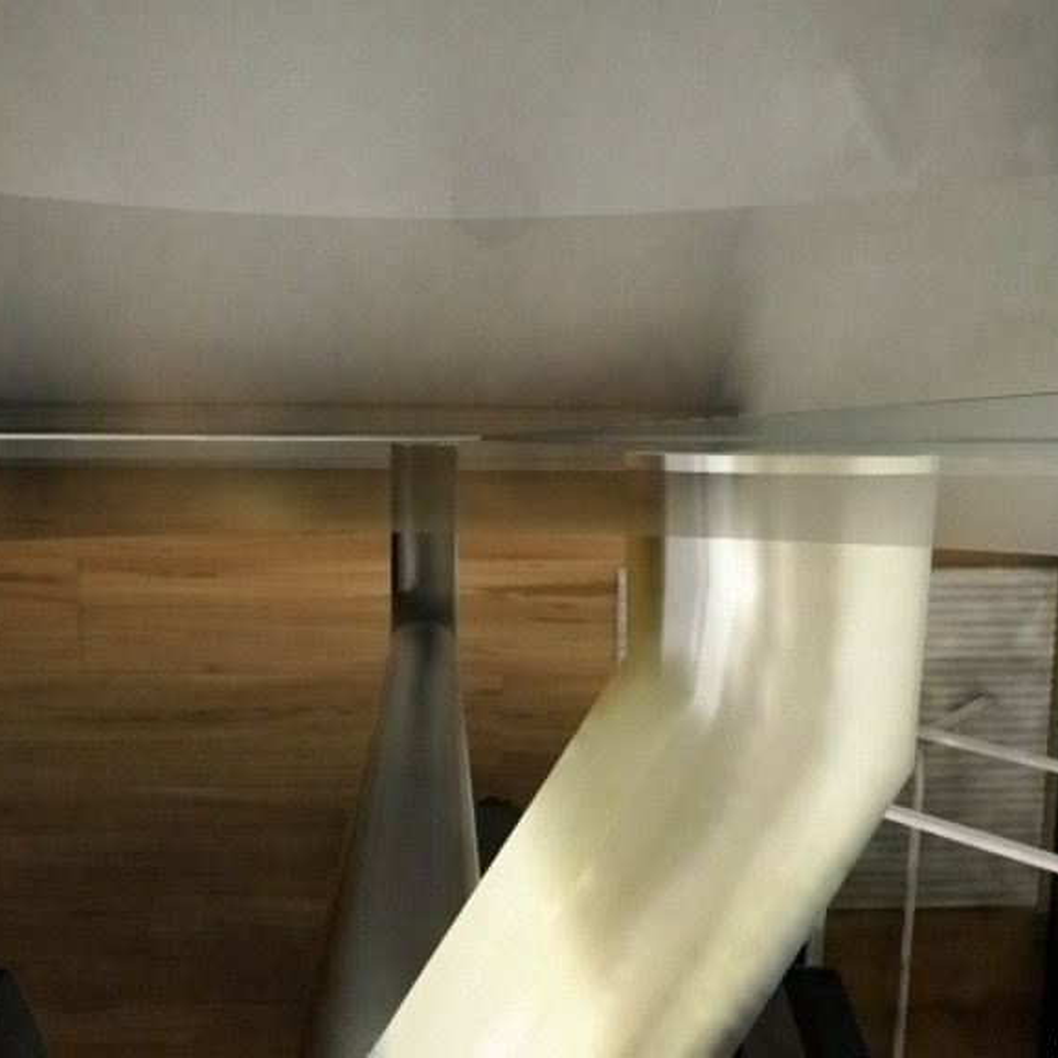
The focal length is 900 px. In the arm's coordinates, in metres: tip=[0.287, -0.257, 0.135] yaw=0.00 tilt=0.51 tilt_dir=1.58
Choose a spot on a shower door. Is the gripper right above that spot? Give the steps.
Shower door: at (939, 416)
Spot straight below the gripper: (417, 649)
Offset right in the image ≈ 0.057 m
Offset up in the image ≈ 0.063 m
Image right, in the arm's axes = (cos(yaw), sin(yaw)) = (cos(0.00), sin(0.00)) = (1.000, 0.000)
Image up, in the arm's axes = (-sin(yaw), cos(yaw)) = (0.000, 1.000)
Move = offset right × image right + offset up × image up = 0.057 × (1.000, 0.000) + 0.063 × (0.000, 1.000) = (0.057, 0.063) m
New position = tip + move = (0.287, -0.257) + (0.057, 0.063) = (0.344, -0.194) m
Length of the move = √(0.057² + 0.063²) = 0.085 m
Lined up (within 0.02 m)? 0.085 ≥ 0.02, so no
